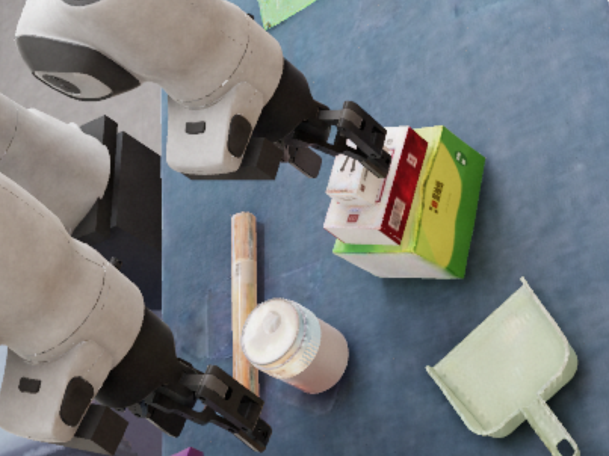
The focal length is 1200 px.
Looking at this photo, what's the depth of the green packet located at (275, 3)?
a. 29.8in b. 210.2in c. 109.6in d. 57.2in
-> d.
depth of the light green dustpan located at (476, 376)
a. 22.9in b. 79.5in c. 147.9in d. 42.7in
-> d.
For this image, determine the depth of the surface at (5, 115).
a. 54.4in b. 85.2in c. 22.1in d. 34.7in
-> a.
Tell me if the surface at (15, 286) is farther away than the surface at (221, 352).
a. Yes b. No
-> b.
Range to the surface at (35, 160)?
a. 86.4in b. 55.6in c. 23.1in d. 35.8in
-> b.
